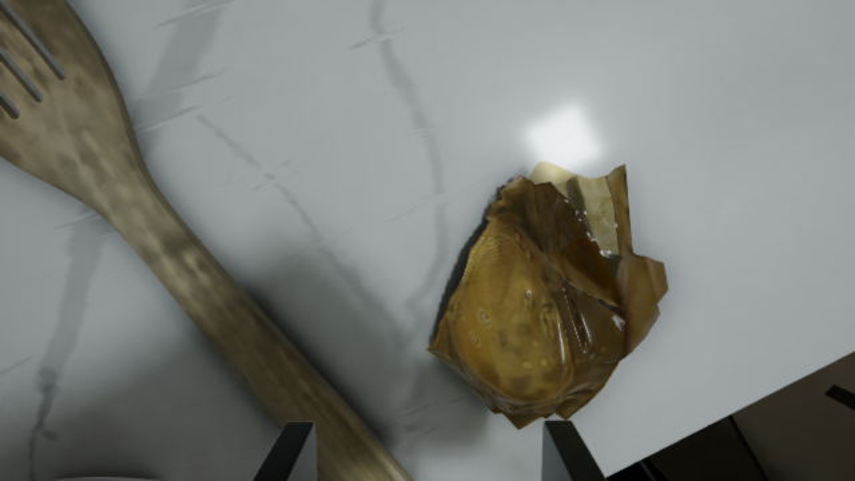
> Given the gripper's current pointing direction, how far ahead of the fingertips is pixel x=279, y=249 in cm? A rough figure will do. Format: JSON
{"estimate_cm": 8}
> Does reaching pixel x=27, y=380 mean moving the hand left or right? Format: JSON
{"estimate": "left"}
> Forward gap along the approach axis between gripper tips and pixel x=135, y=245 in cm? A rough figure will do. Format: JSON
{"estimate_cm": 7}
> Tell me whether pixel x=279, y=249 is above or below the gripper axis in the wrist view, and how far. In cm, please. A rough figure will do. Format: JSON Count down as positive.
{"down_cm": -4}
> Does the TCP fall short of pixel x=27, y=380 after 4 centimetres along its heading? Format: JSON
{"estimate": true}
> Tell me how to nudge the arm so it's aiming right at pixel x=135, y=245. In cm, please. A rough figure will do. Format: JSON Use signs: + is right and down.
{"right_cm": -12, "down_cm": -5}
